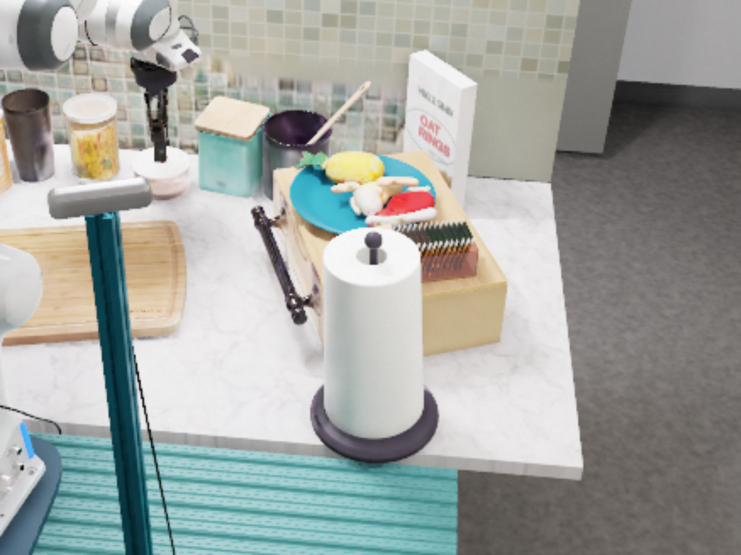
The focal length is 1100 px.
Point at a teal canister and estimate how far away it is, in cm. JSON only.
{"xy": [231, 160], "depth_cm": 211.4}
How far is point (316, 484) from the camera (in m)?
1.581
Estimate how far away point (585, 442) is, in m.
2.818
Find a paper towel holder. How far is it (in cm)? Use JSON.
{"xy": [323, 423], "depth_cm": 164.8}
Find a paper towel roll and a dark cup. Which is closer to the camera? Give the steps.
Paper towel roll: pixel (365, 374), depth ≈ 156.4 cm
Dark cup: pixel (36, 131), depth ≈ 210.1 cm
Comparison: 156.4 < 210.1
Answer: paper towel roll
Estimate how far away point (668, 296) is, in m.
3.326
